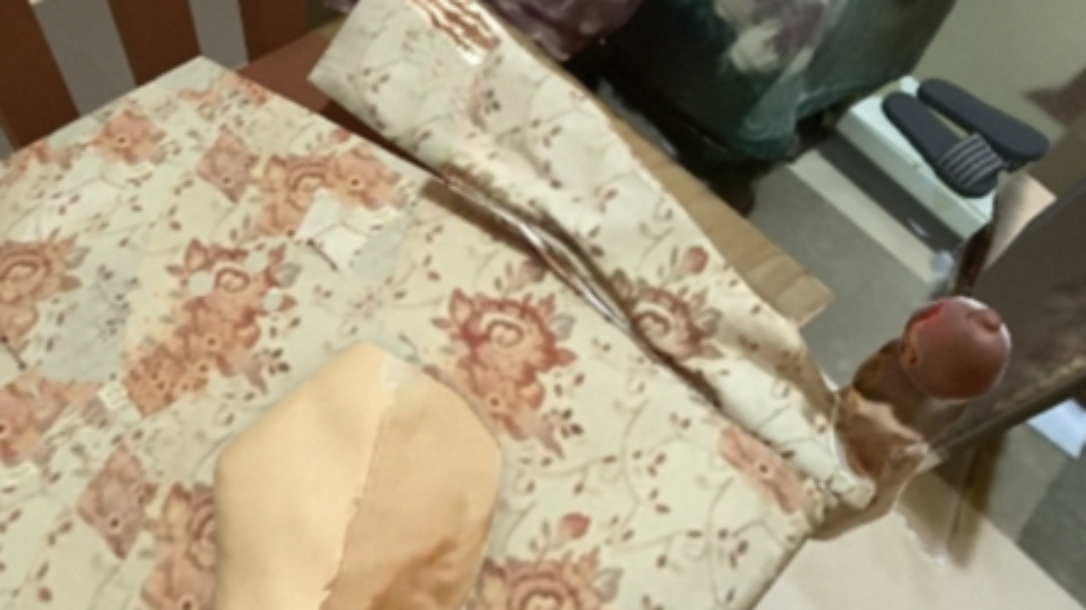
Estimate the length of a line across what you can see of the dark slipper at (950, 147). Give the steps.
True size ≈ 22.2 cm
Opposite edges: (893, 90), (992, 189)
Apparent size = √((992 − 893)² + (189 − 90)²) = 140 px
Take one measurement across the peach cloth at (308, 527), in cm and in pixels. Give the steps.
True size ≈ 15.4 cm
Opposite edges: (213, 502), (477, 573)
Apparent size = √((477 − 213)² + (573 − 502)²) = 273 px
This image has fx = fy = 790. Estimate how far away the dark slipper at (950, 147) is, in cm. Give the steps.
Depth = focal length × true size ÷ apparent size = 790 × 22.2 ÷ 140 = 125.3 cm
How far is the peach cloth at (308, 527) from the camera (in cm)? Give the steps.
Depth = focal length × true size ÷ apparent size = 790 × 15.4 ÷ 273 = 44.6 cm
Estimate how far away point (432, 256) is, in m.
0.55
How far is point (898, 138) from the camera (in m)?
1.26
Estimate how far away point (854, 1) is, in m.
1.04
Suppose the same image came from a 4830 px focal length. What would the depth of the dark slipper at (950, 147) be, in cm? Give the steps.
Depth = focal length × true size ÷ apparent size = 4830 × 22.2 ÷ 140 = 765.9 cm
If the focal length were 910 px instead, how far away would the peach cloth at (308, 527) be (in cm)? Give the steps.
Depth = focal length × true size ÷ apparent size = 910 × 15.4 ÷ 273 = 51.3 cm
